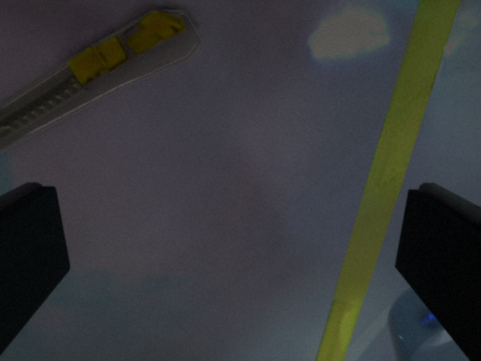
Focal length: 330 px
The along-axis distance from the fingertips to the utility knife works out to 0.083 metres.
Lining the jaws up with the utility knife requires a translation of 0.059 metres to the left and 0.035 metres up.
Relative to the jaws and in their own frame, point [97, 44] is 0.057 metres to the left, 0.044 metres up and 0.081 metres forward.
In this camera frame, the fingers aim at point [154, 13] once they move up.
